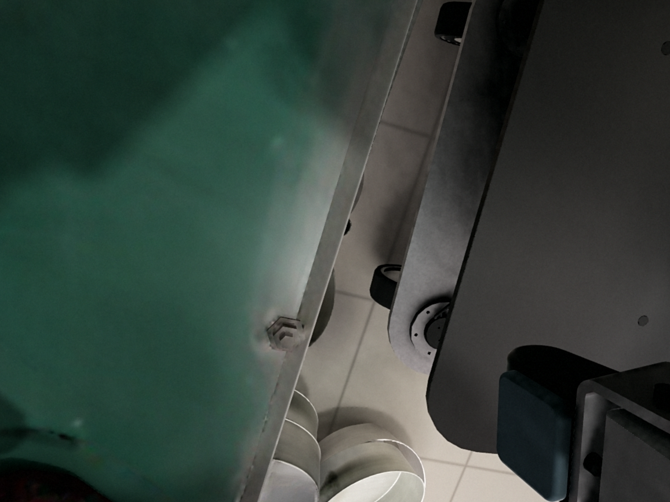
The spot at <573, 350> — depth in centimetres?
62.2

Is the spot at <65, 497> at less than 8 cm from the camera? (Y/N)
N

Depth estimate for the spot at <633, 72>, please. In centimetres, please.
53.5

How far does the camera sit from the spot at <459, 431> in centimetres?
63.2

In this picture, how far from the camera is the spot at <540, 470> in centimetres?
11.0

